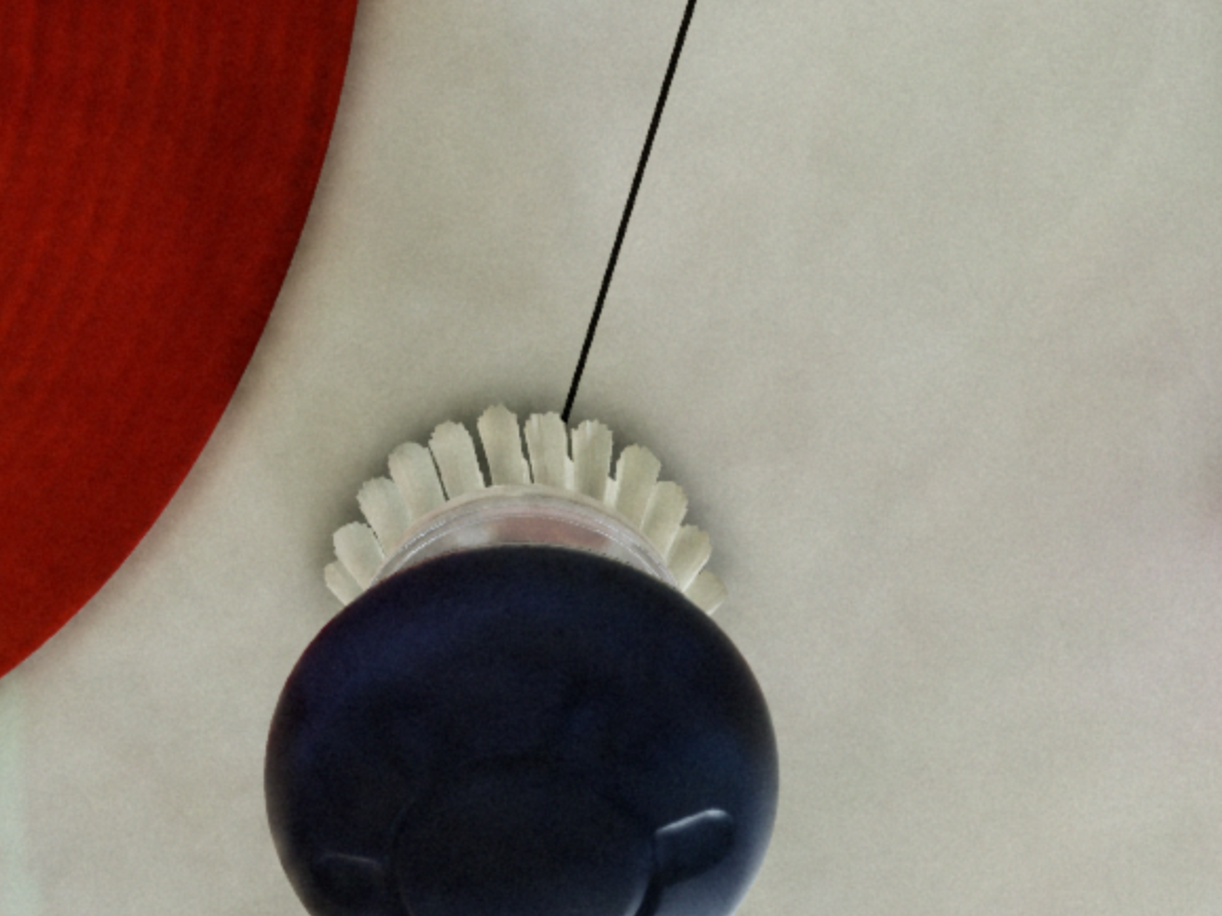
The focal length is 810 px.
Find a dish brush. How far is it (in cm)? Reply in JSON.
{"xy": [615, 792], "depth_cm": 7.7}
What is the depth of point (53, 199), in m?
0.132
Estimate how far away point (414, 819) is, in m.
0.077
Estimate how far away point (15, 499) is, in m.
0.147
